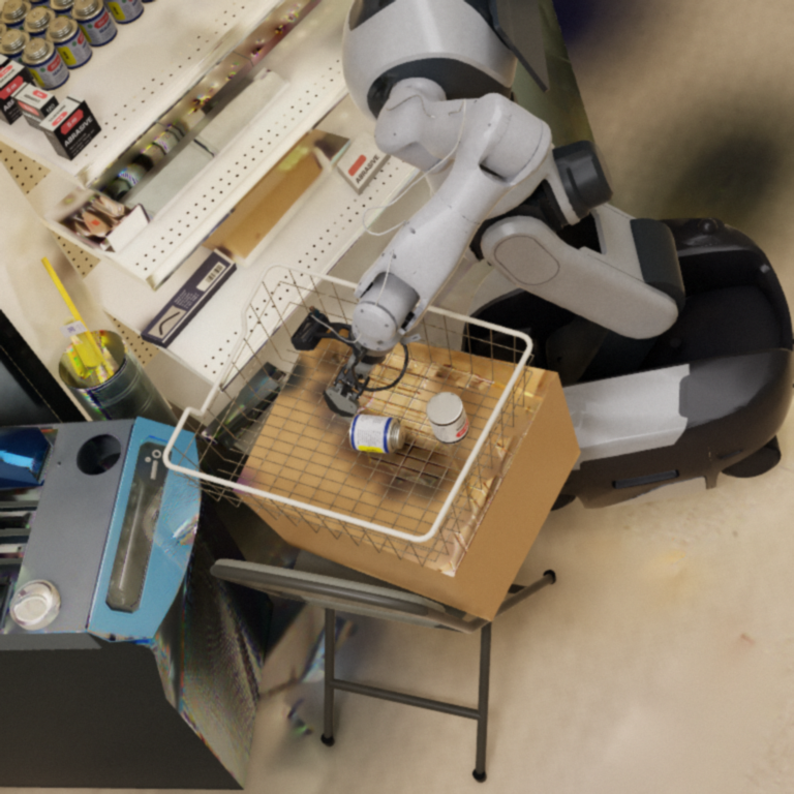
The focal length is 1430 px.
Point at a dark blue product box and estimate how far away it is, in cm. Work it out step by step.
Pixel: (156, 334)
Edge pixels: (151, 343), (227, 257)
Size in the image = sqrt((227 - 151)**2 + (343 - 257)**2) = 115 px
Real size ~ 26.9 cm
Depth = focal length * real size / size in the image = 1430 * 26.9 / 115 = 334.5 cm
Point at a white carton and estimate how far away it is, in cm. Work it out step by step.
Pixel: (359, 171)
Edge pixels: (346, 151), (376, 174)
Size in the image = sqrt((376 - 346)**2 + (174 - 151)**2) = 38 px
Real size ~ 9.2 cm
Depth = focal length * real size / size in the image = 1430 * 9.2 / 38 = 346.2 cm
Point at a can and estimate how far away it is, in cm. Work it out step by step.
Pixel: (54, 73)
Edge pixels: (32, 75), (61, 57)
Size in the image = sqrt((61 - 32)**2 + (75 - 57)**2) = 34 px
Real size ~ 6.7 cm
Depth = focal length * real size / size in the image = 1430 * 6.7 / 34 = 281.8 cm
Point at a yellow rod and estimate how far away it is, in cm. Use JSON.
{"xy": [82, 331], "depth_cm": 315.0}
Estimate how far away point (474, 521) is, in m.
2.54
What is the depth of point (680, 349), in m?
3.25
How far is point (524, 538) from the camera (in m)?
2.75
